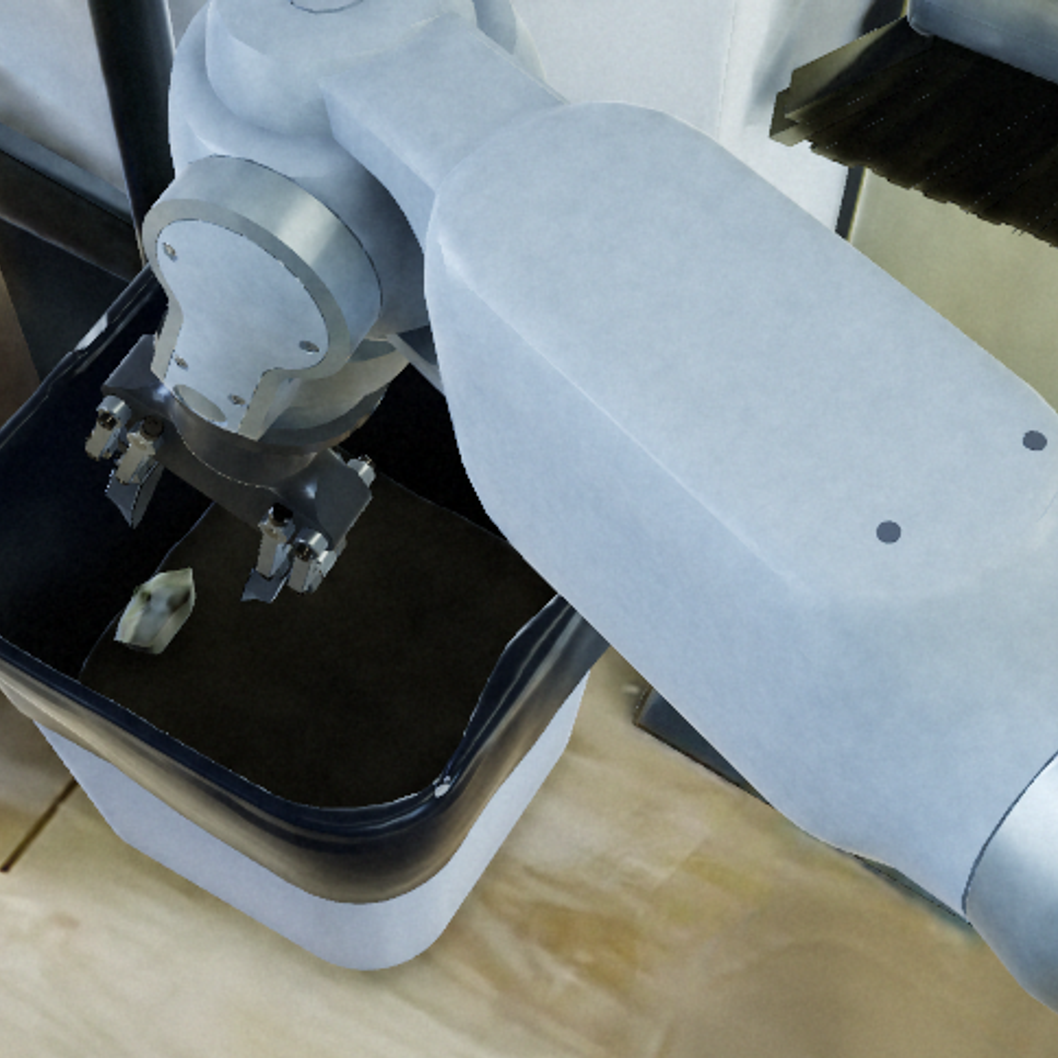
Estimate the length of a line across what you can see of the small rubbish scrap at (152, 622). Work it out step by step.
Physical span ≈ 4.1 cm
Opposite edges: (139, 651), (177, 570)
Span in the image = sqrt((177 - 139)^2 + (651 - 570)^2) = 89 px
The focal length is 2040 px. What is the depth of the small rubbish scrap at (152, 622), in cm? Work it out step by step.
Distance = focal length * physical span / span in the image = 2040 * 4.1 / 89 = 94.0 cm
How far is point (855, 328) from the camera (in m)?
0.40
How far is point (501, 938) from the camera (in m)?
1.00
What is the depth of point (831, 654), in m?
0.37
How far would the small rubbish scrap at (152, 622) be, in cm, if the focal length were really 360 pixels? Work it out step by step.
Distance = focal length * physical span / span in the image = 360 * 4.1 / 89 = 16.6 cm
